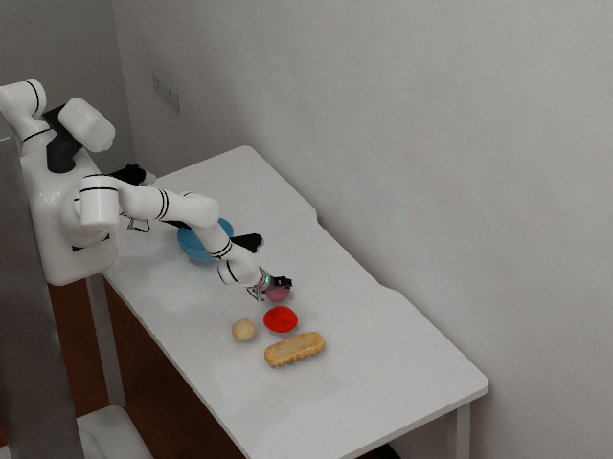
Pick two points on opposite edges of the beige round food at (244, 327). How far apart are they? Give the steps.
True size ~ 5.7 cm
Edge pixels: (235, 337), (251, 321)
Apparent size = sqrt((251 - 235)**2 + (337 - 321)**2) = 23 px
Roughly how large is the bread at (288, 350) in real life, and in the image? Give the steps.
True size ~ 15.4 cm
Edge pixels: (264, 359), (323, 339)
Apparent size = sqrt((323 - 264)**2 + (359 - 339)**2) = 62 px
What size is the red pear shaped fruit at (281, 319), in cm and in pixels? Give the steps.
True size ~ 8.6 cm
Edge pixels: (263, 319), (297, 319)
Apparent size = 297 - 263 = 34 px
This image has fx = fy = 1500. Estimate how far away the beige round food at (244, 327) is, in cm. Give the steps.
Depth = focal length * true size / apparent size = 1500 * 5.7 / 23 = 371.7 cm
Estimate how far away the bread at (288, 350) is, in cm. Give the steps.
Depth = focal length * true size / apparent size = 1500 * 15.4 / 62 = 372.6 cm
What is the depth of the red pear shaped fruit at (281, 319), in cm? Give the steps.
Depth = focal length * true size / apparent size = 1500 * 8.6 / 34 = 379.4 cm
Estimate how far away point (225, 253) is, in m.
3.437
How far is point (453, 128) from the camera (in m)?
3.312
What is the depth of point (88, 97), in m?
5.208
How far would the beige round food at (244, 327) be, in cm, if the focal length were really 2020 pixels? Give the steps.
Depth = focal length * true size / apparent size = 2020 * 5.7 / 23 = 500.6 cm
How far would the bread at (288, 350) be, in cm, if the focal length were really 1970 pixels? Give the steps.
Depth = focal length * true size / apparent size = 1970 * 15.4 / 62 = 489.3 cm
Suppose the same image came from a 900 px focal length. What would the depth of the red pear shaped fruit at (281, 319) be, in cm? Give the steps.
Depth = focal length * true size / apparent size = 900 * 8.6 / 34 = 227.6 cm
